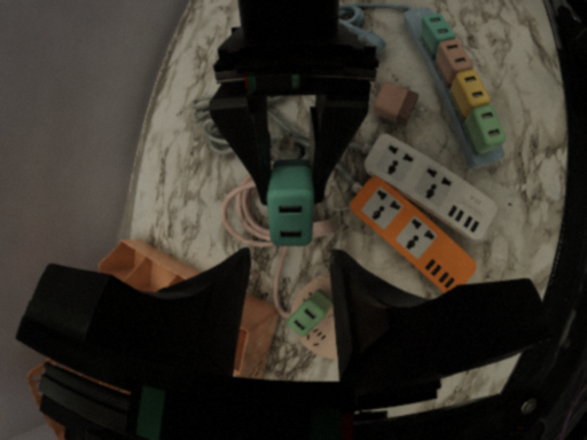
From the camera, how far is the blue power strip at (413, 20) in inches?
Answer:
Around 10.0 inches.
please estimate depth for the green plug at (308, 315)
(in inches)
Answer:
Around 10.1 inches.
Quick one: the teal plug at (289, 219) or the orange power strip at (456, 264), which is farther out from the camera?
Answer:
The orange power strip.
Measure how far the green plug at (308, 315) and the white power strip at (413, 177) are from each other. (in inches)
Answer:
Around 7.2 inches.
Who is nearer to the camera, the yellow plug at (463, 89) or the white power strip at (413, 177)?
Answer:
The yellow plug.
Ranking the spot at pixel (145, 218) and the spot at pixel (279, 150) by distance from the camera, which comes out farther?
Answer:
The spot at pixel (145, 218).
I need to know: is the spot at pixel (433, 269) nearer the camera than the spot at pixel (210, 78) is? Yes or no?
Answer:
Yes.
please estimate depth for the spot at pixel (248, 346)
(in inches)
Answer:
Around 10.8 inches.
